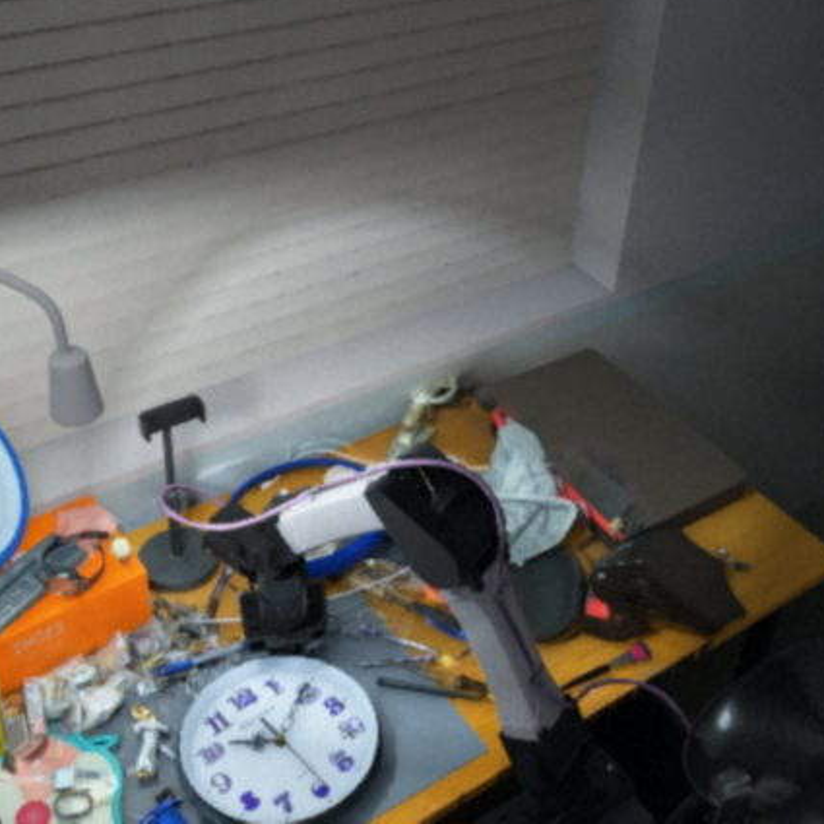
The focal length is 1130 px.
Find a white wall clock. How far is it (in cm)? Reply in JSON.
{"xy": [245, 764], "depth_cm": 128.1}
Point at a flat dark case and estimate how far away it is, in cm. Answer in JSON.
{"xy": [605, 443], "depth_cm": 177.8}
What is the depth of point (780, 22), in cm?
190.7
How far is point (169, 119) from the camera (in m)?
1.460
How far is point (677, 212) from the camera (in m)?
2.016
